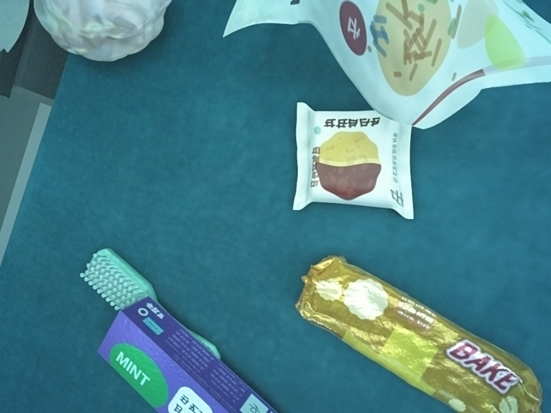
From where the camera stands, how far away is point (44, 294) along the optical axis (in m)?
0.413

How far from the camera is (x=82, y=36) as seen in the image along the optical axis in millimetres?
333

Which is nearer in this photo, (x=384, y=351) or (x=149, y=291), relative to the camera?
(x=384, y=351)

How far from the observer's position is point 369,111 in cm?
32.1

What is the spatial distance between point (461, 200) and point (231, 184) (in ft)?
0.644

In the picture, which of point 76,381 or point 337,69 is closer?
point 337,69

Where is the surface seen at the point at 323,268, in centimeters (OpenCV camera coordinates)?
(3.5, 4.5, 29.2)

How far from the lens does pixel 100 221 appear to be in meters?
0.400

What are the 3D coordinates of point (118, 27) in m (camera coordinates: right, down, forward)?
(-0.127, -0.145, 0.324)

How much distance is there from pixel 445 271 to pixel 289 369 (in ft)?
0.509

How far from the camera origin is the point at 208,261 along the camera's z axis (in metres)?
0.370

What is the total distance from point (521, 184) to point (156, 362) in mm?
321

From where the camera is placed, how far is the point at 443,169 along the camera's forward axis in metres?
0.324

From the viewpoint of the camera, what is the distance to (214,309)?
1.202 feet

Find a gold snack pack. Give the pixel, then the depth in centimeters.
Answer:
(439,360), 26.7 centimeters

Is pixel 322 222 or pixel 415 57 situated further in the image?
pixel 322 222

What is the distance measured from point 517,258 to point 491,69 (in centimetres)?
17.9

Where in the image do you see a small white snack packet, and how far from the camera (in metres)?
(353,140), 0.319 metres

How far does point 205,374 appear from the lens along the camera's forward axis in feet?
1.070
